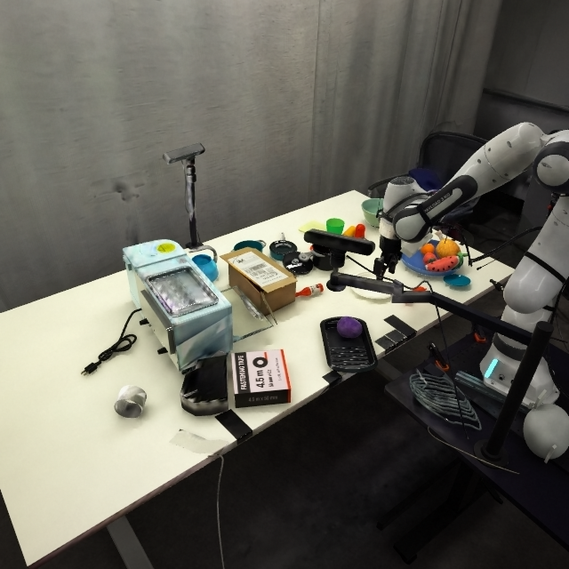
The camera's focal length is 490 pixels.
depth check: the surface at (x=132, y=440) beyond the light blue toaster oven @ (x=238, y=320)?
no
Please report how much more distance separates the camera from the watermelon slice plush toy @ (x=447, y=264) than from the surface at (x=1, y=49). Give it in meters. Round it.
It's 0.3 metres deeper.
which one is more distant the surface at (x=148, y=201) or the brown cardboard box @ (x=257, y=267)
The surface at (x=148, y=201), it's more distant.
How far away from the viewer does the surface at (x=131, y=267) sit, in meters? Round it.
The depth is 1.6 metres.
